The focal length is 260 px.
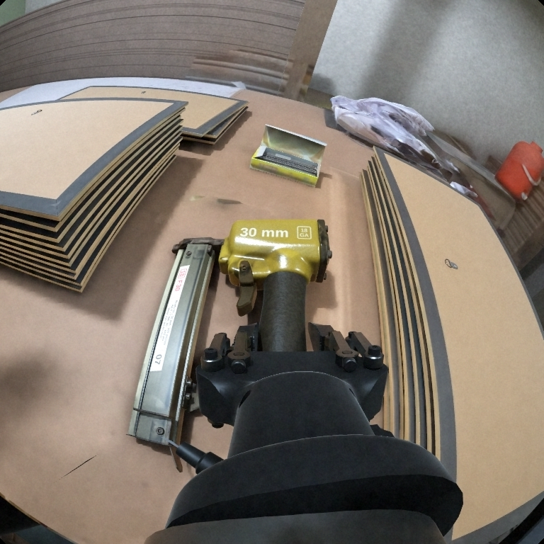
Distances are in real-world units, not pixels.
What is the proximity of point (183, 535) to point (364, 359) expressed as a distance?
0.11 metres

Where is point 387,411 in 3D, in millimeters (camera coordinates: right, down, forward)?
(106, 129, 203)

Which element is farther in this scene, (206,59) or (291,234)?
(206,59)

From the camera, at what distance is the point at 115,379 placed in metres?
0.19

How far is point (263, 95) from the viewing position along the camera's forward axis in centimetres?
83.2

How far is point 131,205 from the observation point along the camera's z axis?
11.55 inches

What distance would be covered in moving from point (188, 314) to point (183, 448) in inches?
6.13

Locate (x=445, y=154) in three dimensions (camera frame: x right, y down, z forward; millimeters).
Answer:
(957, -652, 1128)

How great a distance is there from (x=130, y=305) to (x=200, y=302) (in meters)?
0.08

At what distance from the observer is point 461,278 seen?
24.6cm

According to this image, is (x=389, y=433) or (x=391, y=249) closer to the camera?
(x=389, y=433)

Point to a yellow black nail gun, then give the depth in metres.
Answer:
[163, 404], 0.164 metres

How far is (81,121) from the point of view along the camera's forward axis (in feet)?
0.82

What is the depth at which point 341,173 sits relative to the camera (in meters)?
0.52

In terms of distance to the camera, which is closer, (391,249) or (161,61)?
(391,249)

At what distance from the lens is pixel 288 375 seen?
0.282ft

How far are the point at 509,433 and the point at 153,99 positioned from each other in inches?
24.41

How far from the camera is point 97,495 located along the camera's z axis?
0.390 ft
